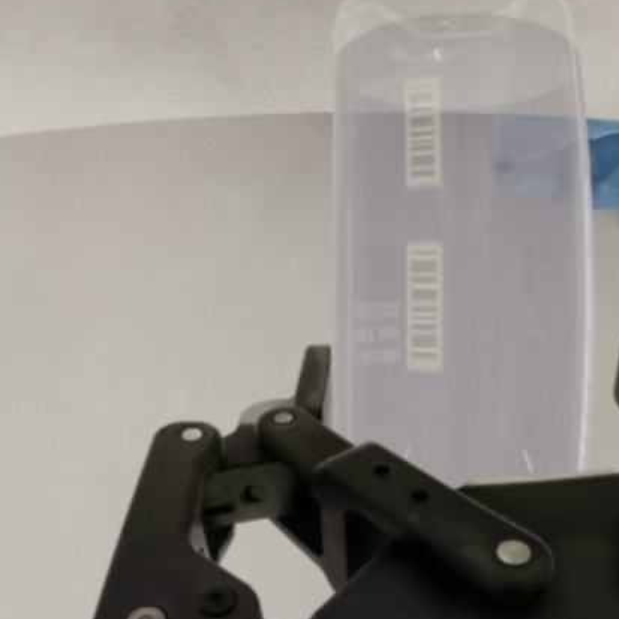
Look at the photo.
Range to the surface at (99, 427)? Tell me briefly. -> Roughly 476 millimetres from the viewpoint.
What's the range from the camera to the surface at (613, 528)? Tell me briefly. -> Roughly 79 millimetres from the viewpoint.
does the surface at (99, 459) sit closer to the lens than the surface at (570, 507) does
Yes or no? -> No.
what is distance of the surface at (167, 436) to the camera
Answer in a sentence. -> The depth is 110 millimetres.
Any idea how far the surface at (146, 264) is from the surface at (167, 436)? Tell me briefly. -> Straight line: 414 millimetres.
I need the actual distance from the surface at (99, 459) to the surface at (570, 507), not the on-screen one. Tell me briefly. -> roughly 464 millimetres
